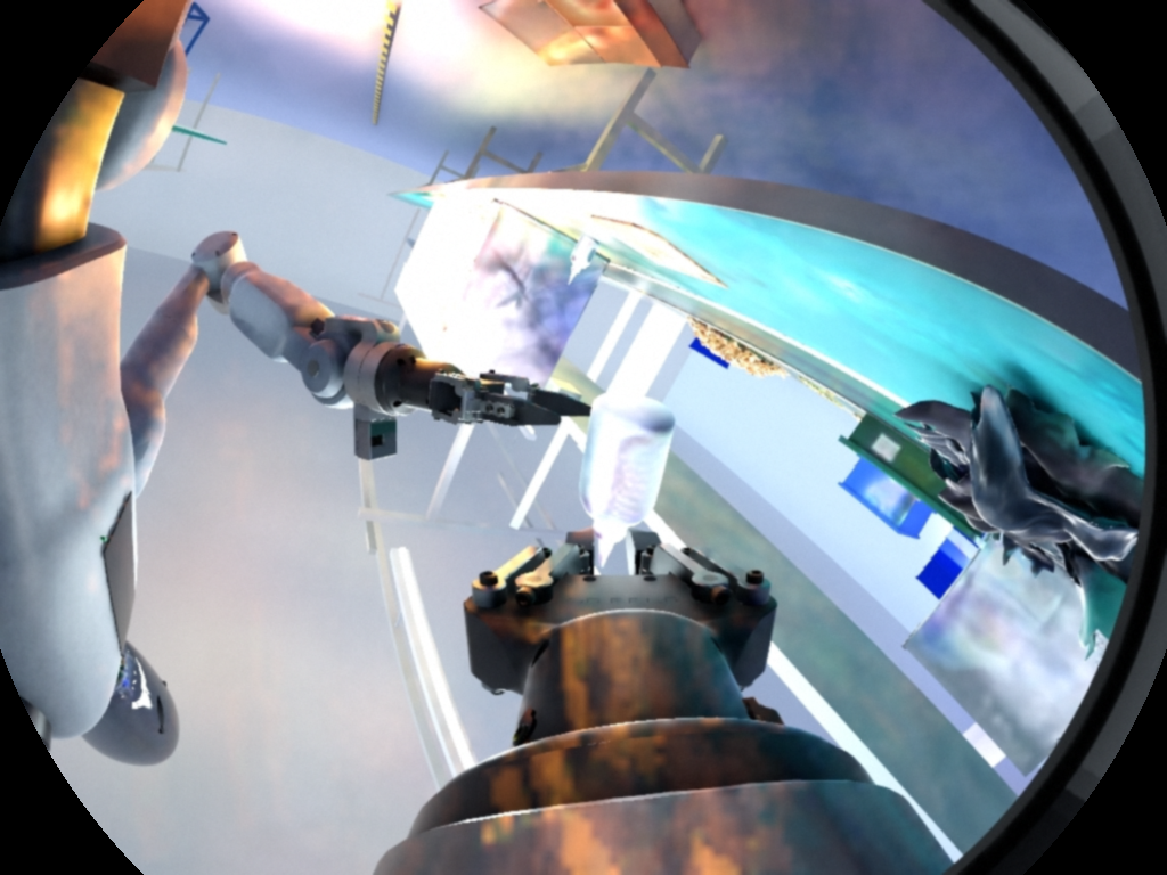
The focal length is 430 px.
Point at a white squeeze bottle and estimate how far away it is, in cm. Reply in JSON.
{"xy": [615, 443], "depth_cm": 18.2}
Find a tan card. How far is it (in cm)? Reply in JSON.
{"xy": [652, 246], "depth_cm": 51.2}
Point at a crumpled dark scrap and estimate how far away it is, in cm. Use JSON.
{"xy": [998, 480], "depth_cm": 16.8}
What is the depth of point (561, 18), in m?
0.799
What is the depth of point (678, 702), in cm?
5.5
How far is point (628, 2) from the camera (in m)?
0.646
